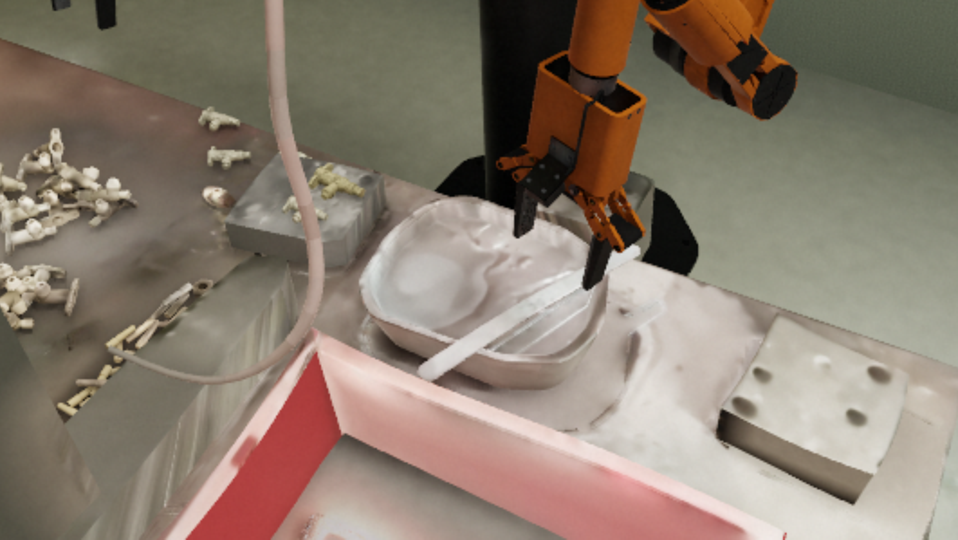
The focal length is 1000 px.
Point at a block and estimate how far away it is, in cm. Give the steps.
Pixel: (780, 403)
Endpoints: (745, 373), (891, 445)
Span in the image = sqrt((891 - 745)^2 + (445 - 373)^2) = 163 px
Actual span ≈ 13.9 cm
Depth = focal length * actual span / span in the image = 1000 * 13.9 / 163 = 85.3 cm
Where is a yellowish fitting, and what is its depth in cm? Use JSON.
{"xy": [320, 174], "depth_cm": 113.0}
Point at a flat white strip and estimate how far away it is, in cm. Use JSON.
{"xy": [444, 360], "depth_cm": 92.2}
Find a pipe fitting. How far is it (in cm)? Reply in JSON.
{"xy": [33, 233], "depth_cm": 111.9}
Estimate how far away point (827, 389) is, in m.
0.921
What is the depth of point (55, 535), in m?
0.788
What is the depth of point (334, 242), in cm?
107.4
